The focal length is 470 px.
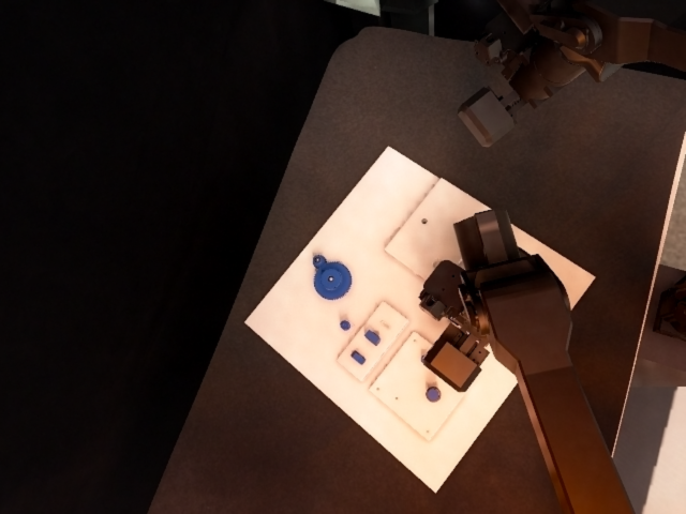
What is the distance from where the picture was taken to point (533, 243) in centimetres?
71.6

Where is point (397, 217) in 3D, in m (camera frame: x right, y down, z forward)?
(0.088, -0.064, 0.769)

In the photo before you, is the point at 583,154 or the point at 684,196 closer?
the point at 583,154

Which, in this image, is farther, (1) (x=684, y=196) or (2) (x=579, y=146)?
(1) (x=684, y=196)

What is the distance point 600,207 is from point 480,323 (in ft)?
1.44

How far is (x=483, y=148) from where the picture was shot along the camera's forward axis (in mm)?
780

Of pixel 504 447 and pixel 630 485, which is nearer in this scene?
pixel 504 447

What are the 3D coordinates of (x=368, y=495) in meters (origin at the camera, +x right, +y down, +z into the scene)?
(0.036, 0.341, 0.674)

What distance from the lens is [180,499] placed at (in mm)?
723

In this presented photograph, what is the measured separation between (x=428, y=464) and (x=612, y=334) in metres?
0.32

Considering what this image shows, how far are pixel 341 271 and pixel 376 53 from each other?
421 millimetres

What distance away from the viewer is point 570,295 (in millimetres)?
686

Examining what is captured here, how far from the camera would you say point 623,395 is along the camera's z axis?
0.65 m

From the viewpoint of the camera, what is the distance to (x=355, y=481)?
2.238 ft

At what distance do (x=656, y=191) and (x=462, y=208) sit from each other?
286 mm

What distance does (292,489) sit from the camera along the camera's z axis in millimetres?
696

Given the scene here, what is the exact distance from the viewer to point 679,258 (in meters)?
1.47
